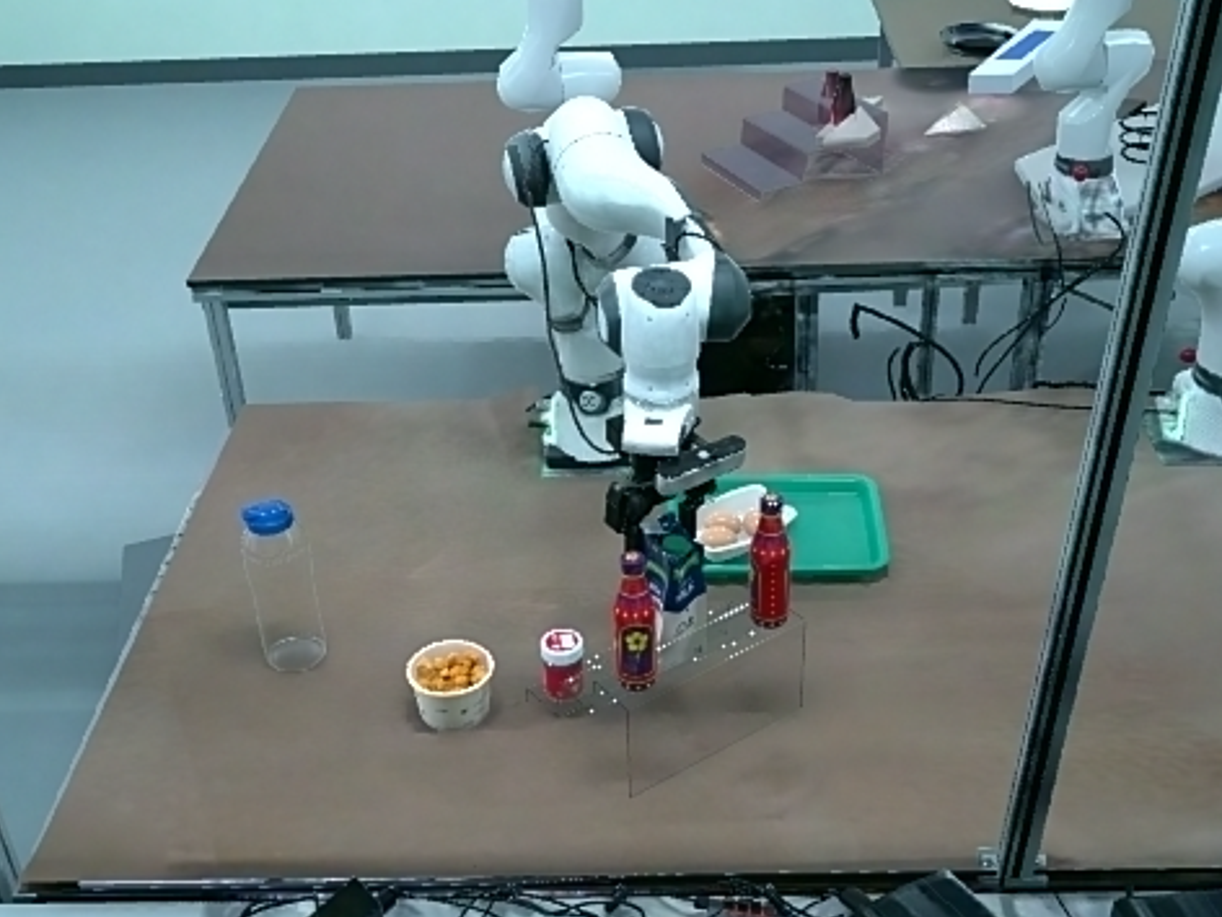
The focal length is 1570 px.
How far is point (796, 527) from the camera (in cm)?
244.9
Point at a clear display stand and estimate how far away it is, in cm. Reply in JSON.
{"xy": [664, 726], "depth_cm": 194.3}
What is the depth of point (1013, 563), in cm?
235.5
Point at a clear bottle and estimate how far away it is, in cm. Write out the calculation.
Position in the image: (273, 578)
Edges: (254, 603), (315, 593)
Apparent size = √((315 − 254)² + (603 − 593)²) = 62 px
Physical size ≈ 8.4 cm
Depth = focal length × physical size ÷ apparent size = 1570 × 8.4 ÷ 62 = 212.7 cm
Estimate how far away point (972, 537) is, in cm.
241.5
